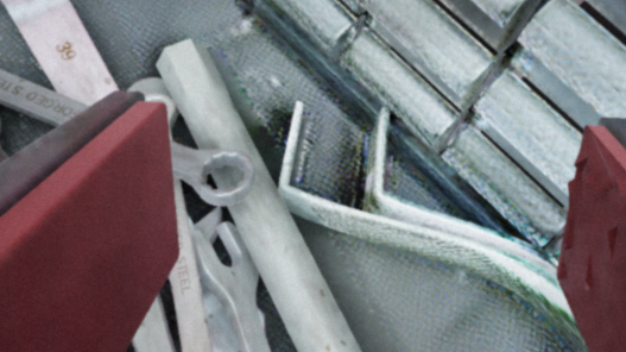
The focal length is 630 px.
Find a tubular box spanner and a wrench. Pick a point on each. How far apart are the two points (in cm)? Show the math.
Tubular box spanner: pixel (297, 278), depth ≈ 22.9 cm
Wrench: pixel (231, 281), depth ≈ 22.7 cm
Difference across the image ≈ 2.4 cm
Depth difference = 22.9 − 22.7 = 0.2 cm
Straight-line distance = √(difference across the image² + depth difference²) = √(2.4² + 0.2²) = 2.4 cm
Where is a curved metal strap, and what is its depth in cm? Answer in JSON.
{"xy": [495, 252], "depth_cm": 24.0}
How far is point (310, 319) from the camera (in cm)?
22.5
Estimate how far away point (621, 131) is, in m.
0.07
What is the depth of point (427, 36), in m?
0.21
